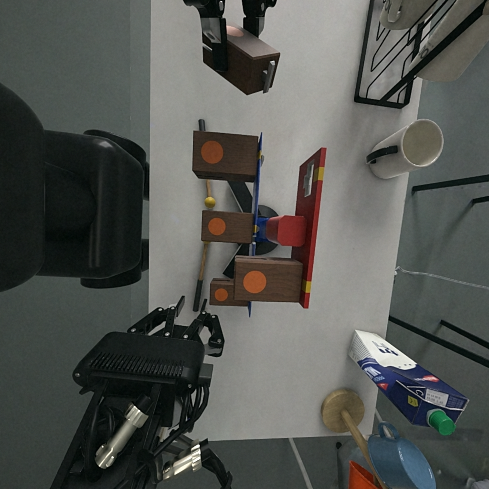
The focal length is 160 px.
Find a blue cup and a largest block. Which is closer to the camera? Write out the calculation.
Blue cup: pixel (412, 472), depth ~ 25.8 cm
Largest block: pixel (232, 161), depth ~ 22.5 cm
Compare the depths: 22.5 < 25.8
Answer: largest block
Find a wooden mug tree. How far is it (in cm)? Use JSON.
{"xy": [343, 403], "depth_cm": 41.1}
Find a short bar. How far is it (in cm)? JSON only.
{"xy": [294, 227], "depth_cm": 15.5}
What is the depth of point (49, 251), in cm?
27.4
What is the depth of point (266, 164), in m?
0.355
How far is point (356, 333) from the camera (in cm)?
40.3
